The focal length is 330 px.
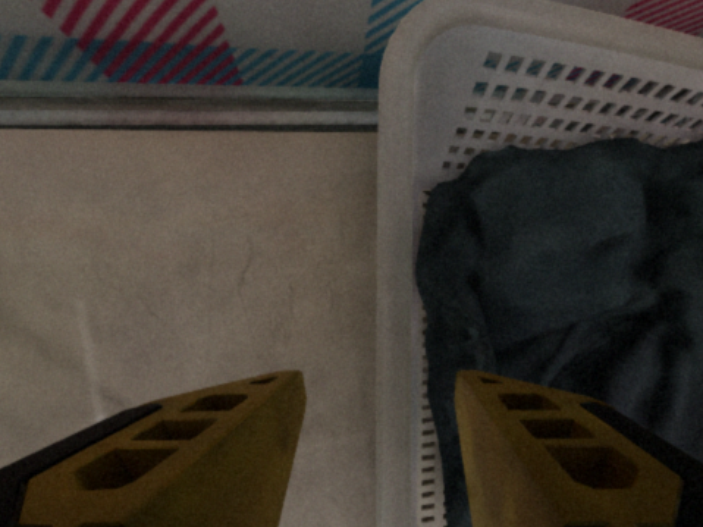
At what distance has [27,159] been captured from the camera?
220 mm

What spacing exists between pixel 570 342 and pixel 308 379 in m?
0.185

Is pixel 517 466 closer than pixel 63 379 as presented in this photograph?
Yes

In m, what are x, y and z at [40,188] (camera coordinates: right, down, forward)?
(-0.161, -0.035, 0.219)

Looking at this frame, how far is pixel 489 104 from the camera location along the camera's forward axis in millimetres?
168

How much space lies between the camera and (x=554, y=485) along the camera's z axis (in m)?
0.034

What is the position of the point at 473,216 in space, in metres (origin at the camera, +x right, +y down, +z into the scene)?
(0.085, -0.027, 0.206)

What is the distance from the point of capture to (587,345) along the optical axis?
0.659 ft

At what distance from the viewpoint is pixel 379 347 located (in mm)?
116

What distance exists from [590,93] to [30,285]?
314 millimetres

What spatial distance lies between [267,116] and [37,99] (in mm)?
148

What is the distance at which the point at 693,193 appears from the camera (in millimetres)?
169

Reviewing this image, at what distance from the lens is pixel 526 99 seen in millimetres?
163

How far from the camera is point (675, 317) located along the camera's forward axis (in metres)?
0.166

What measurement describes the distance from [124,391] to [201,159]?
144 millimetres

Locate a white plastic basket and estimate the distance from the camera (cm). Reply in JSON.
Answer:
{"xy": [471, 28], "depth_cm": 13.5}

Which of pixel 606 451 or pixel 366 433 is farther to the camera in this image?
pixel 366 433

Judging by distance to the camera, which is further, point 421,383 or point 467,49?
point 421,383
